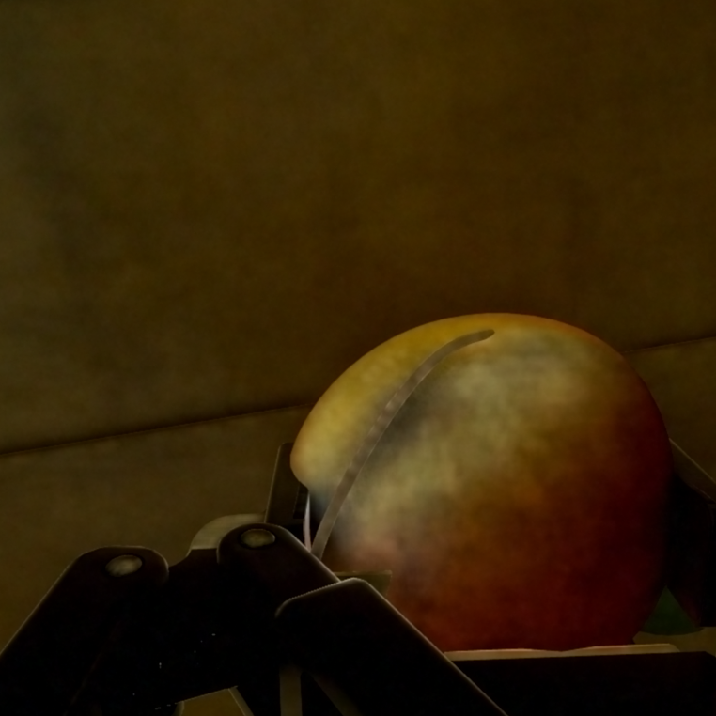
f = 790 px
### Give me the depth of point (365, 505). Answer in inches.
4.9

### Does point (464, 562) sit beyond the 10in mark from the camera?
No.

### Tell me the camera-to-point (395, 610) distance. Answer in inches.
3.6

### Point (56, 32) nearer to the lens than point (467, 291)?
Yes.

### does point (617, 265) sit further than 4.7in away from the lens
Yes.

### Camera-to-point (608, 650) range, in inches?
3.7

